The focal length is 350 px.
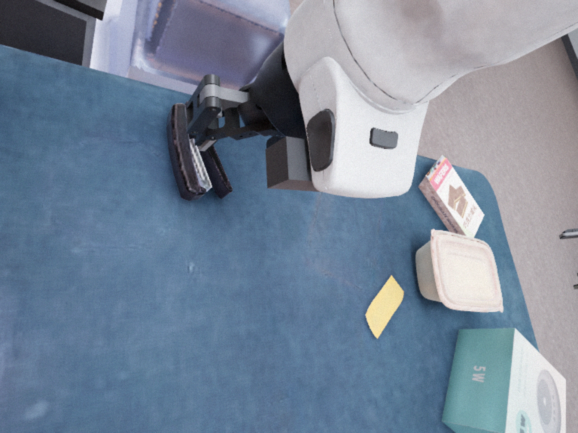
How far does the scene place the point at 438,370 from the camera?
0.564 m

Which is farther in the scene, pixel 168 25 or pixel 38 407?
pixel 168 25

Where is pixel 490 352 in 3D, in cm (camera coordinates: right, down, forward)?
(32.1, 21.7, 55.2)

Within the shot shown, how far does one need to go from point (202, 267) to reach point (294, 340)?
0.492ft

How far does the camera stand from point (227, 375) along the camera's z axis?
0.379 meters

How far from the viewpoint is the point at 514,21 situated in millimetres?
125

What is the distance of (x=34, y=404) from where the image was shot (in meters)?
0.287

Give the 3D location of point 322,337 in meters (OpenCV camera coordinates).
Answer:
(0.045, 0.161, 0.460)

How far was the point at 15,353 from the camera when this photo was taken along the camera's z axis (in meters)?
0.289

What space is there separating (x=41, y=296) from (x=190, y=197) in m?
0.168

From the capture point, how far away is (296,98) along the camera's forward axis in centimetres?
21.5

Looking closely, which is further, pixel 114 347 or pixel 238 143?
pixel 238 143

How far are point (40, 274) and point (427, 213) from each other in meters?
0.616

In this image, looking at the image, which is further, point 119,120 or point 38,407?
point 119,120

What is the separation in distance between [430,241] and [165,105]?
0.445 metres

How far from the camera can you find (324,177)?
0.187 meters

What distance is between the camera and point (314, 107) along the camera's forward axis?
19.1 centimetres

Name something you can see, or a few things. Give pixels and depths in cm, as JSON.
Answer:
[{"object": "yellow sticky note", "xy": [393, 294], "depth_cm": 55.4}]
